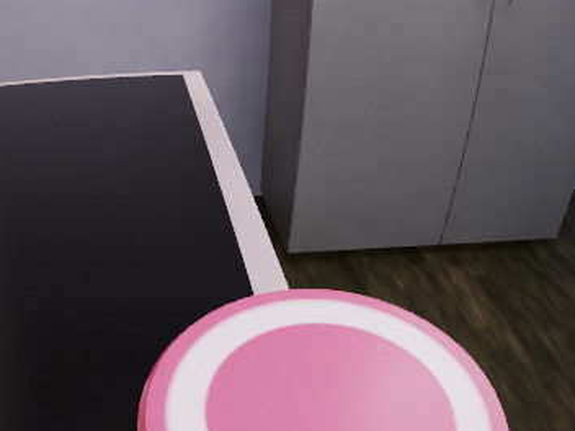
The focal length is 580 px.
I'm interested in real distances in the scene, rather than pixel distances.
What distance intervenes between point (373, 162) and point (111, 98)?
1242mm

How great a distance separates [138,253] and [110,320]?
8.3 cm

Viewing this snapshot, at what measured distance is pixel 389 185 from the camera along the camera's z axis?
6.381ft

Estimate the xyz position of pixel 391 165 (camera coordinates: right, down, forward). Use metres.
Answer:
(0.346, -0.165, 1.905)

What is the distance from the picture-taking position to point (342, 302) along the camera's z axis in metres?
0.14

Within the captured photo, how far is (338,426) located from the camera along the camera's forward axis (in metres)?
0.11

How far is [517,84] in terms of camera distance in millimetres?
1860

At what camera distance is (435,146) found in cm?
190.8

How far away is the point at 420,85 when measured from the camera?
177.5 centimetres

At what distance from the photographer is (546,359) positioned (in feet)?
5.69

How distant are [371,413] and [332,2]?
1589 mm

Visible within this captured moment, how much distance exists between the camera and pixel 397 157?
6.215ft

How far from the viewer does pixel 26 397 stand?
0.32 metres

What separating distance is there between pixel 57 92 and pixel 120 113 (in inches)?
5.26

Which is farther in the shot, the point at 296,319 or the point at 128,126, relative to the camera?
the point at 128,126

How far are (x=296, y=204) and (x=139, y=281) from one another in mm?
1476

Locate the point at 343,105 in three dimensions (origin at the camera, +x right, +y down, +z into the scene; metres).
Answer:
(0.177, -0.333, 1.746)

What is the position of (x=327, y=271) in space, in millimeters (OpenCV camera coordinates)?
(140, 192, 2001)

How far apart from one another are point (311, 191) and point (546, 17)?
1006 millimetres
